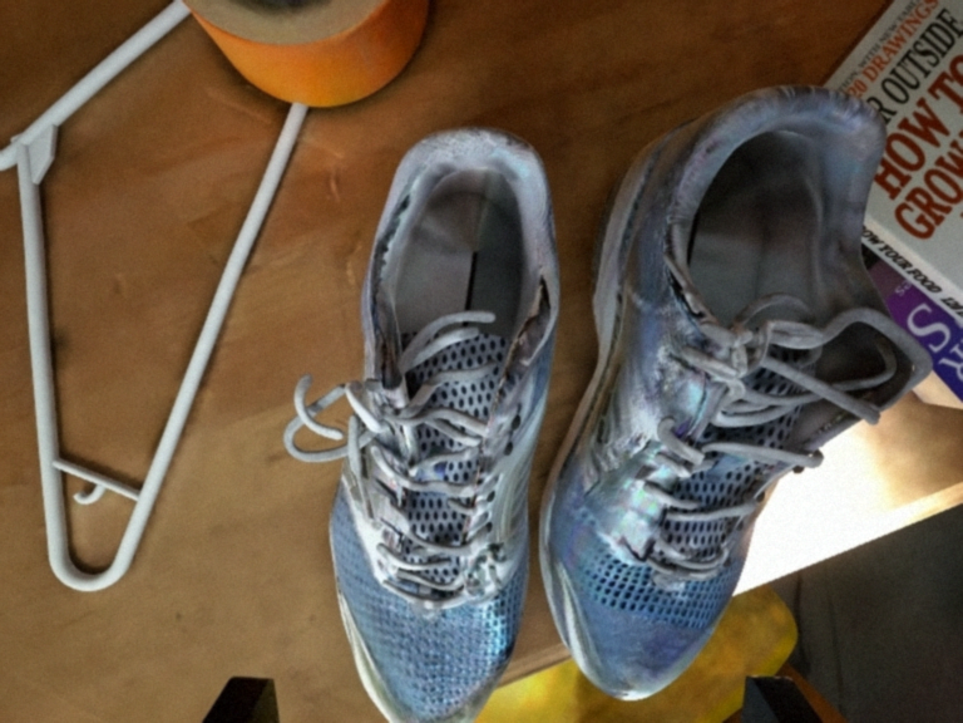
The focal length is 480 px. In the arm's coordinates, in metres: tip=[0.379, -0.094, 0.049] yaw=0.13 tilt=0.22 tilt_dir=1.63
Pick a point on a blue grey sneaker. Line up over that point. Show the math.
Blue grey sneaker: pixel (489, 345)
Where the gripper would land: (491, 528)
Error right in the picture ≈ -0.001 m
Error up in the picture ≈ 0.069 m
Picture right, in the arm's axes = (cos(yaw), sin(yaw)) = (cos(0.13), sin(0.13)) = (0.992, 0.130)
Picture up, in the arm's axes = (-sin(yaw), cos(yaw)) = (-0.130, 0.992)
Move = error right × picture right + error up × picture up = -0.001 × (0.992, 0.130) + 0.069 × (-0.130, 0.992) = (-0.010, 0.068) m
Target = tip + move = (0.379, -0.094) + (-0.010, 0.068) = (0.369, -0.026) m
Distance to move = √((-0.010)² + 0.068²) = 0.069 m
Lined up before the move (within 0.02 m)? 0.069 ≥ 0.02, so no
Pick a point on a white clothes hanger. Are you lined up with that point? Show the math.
White clothes hanger: pixel (21, 151)
Where the gripper would land: (491, 528)
Error right in the picture ≈ -0.245 m
Error up in the picture ≈ 0.174 m
Picture right, in the arm's axes = (cos(yaw), sin(yaw)) = (cos(0.13), sin(0.13)) = (0.992, 0.130)
Picture up, in the arm's axes = (-sin(yaw), cos(yaw)) = (-0.130, 0.992)
Move = error right × picture right + error up × picture up = -0.245 × (0.992, 0.130) + 0.174 × (-0.130, 0.992) = (-0.266, 0.141) m
Target = tip + move = (0.379, -0.094) + (-0.266, 0.141) = (0.113, 0.047) m
Distance to move = √((-0.266)² + 0.141²) = 0.301 m
Lined up (within 0.02 m)? 0.301 ≥ 0.02, so no
